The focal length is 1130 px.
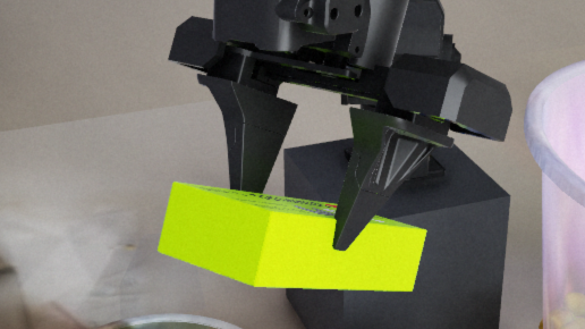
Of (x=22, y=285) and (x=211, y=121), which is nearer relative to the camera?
(x=22, y=285)

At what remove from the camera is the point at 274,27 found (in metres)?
0.52

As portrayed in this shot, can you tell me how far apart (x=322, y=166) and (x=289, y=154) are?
0.03m

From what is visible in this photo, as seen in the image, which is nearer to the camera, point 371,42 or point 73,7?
point 371,42

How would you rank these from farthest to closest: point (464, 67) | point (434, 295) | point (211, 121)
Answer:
point (211, 121) > point (434, 295) > point (464, 67)

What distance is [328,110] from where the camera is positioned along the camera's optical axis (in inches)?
54.77

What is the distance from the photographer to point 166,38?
1618mm

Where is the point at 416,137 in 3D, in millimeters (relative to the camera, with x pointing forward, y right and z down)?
(560, 62, -13)

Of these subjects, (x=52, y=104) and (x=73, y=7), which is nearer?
(x=52, y=104)

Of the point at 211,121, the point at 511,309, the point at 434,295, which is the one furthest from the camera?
the point at 211,121

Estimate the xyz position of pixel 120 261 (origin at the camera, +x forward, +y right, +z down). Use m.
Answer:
(1.088, -0.165, 0.093)

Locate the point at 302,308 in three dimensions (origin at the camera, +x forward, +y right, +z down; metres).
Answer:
(0.984, 0.008, 0.125)

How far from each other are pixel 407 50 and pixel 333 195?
0.14 metres

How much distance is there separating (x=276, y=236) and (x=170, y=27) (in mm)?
1165

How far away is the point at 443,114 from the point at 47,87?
1.03 metres

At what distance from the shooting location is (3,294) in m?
1.04

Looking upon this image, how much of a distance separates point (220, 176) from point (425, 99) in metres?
0.74

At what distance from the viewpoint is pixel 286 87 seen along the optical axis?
1.46m

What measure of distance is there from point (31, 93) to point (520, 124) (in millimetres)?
617

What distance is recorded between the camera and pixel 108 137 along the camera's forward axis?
1.33m

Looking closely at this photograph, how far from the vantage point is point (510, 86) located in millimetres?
1450

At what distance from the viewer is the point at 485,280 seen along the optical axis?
911 millimetres

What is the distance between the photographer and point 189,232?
1.805 ft
